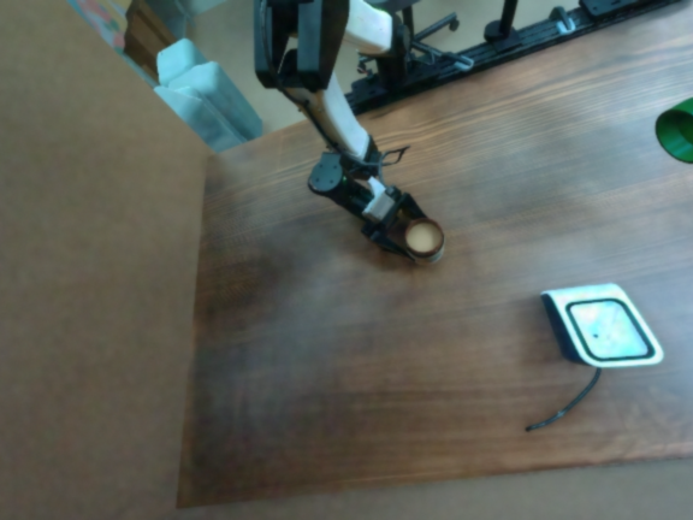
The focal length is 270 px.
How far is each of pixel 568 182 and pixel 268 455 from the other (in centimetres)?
72.9

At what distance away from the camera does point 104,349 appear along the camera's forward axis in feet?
1.502

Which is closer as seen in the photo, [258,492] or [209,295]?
[258,492]

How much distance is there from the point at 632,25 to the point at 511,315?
25.54 inches

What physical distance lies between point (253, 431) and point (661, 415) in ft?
2.084

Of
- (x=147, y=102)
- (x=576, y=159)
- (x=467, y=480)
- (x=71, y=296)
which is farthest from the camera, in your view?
(x=147, y=102)

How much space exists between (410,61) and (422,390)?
2.205 feet

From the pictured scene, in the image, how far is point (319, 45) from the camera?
0.296 meters

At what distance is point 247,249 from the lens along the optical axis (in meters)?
0.653

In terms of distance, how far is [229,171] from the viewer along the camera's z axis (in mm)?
750

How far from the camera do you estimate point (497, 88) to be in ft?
1.858

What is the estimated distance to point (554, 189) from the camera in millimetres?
469

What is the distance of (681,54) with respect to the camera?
1.519ft

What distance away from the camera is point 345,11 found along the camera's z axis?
324mm

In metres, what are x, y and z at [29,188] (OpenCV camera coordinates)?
(-0.423, -0.097, 0.403)

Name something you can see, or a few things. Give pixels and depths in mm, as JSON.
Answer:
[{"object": "jar", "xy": [416, 243], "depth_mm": 448}, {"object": "white barcode scanner", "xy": [609, 338], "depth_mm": 349}]

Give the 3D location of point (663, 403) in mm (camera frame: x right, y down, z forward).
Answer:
(439, 198, 343)

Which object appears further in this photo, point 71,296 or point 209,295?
point 209,295
